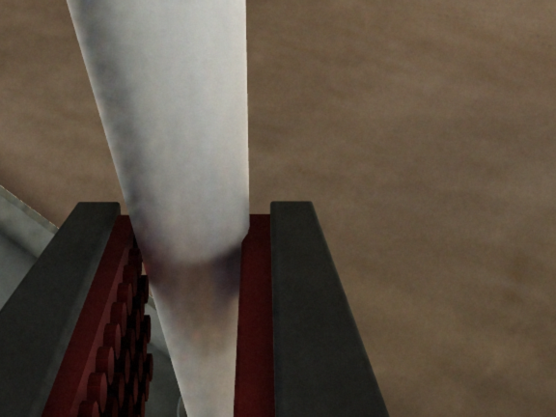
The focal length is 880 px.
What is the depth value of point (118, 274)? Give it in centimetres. 8.4
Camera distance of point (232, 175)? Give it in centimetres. 7.6
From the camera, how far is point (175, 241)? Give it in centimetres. 8.2
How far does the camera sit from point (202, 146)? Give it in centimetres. 6.8
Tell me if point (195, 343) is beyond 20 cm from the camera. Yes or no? No
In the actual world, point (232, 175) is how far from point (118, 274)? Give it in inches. 0.7
